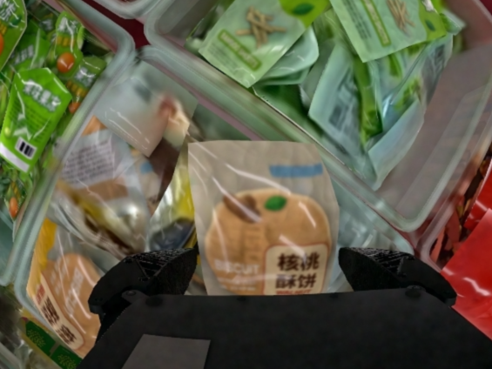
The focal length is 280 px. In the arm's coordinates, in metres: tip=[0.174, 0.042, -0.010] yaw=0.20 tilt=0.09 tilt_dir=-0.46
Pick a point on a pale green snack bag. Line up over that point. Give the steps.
Pale green snack bag: pixel (403, 23)
Spot straight below the gripper: (264, 237)
Offset right in the picture ≈ 0.147 m
Offset up in the picture ≈ 0.206 m
Picture right, in the arm's axes = (cos(yaw), sin(yaw)) = (cos(0.20), sin(0.20)) = (0.980, 0.199)
Picture up, in the arm's axes = (-sin(yaw), cos(yaw)) = (-0.199, 0.980)
Move = offset right × picture right + offset up × picture up = 0.147 × (0.980, 0.199) + 0.206 × (-0.199, 0.980) = (0.103, 0.231) m
New position = tip + move = (0.174, 0.042) + (0.103, 0.231) = (0.277, 0.273) m
Distance to move = √(0.103² + 0.231²) = 0.253 m
Lined up before the move (within 0.02 m)? 0.253 ≥ 0.02, so no
